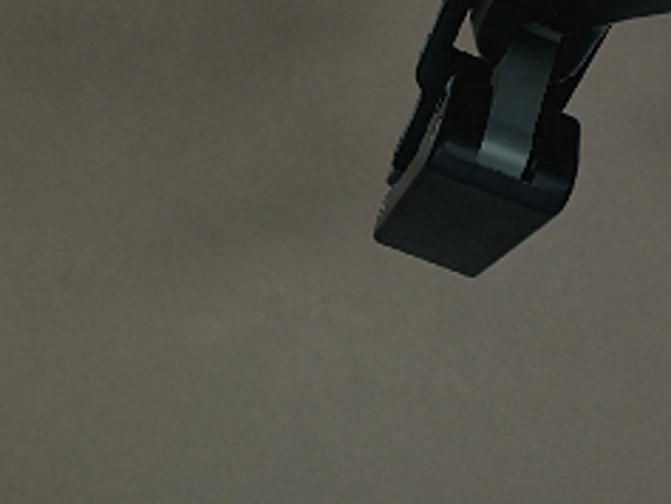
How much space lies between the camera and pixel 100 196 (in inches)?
16.17

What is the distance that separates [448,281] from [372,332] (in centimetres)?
4.0

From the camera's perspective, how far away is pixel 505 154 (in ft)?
0.543

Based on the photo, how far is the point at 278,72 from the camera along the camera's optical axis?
415 mm

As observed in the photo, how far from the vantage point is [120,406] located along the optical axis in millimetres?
396

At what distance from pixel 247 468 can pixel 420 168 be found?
0.248m

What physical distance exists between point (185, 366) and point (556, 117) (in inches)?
10.20

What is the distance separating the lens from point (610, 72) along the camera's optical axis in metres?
0.405

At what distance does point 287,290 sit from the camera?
1.308ft

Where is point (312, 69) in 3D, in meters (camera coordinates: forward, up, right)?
(0.414, 0.085, -0.011)

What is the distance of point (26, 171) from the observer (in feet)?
1.361

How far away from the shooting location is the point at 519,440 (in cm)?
38.3

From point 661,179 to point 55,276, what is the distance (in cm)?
27.3

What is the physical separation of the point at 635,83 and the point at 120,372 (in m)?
0.262

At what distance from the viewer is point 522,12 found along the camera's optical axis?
167 mm

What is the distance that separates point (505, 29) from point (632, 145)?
248 mm

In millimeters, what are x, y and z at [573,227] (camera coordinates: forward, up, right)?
(395, 11, 103)

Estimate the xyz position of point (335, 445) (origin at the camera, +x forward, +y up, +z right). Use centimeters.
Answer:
(38.7, -8.2, 0.0)
